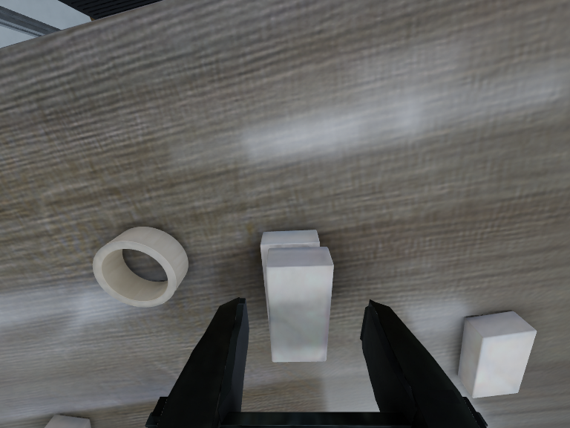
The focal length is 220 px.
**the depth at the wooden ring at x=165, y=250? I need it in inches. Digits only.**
4.4

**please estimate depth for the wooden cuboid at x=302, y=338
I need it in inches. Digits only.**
4.3

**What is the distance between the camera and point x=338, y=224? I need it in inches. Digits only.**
4.7

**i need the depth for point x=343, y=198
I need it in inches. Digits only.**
4.4

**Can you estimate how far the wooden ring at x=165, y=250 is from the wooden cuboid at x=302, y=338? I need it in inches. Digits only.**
3.2

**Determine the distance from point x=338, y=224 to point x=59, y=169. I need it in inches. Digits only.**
5.5

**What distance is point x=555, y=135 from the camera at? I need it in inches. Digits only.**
4.0

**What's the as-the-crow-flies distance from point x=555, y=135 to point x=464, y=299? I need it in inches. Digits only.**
3.8

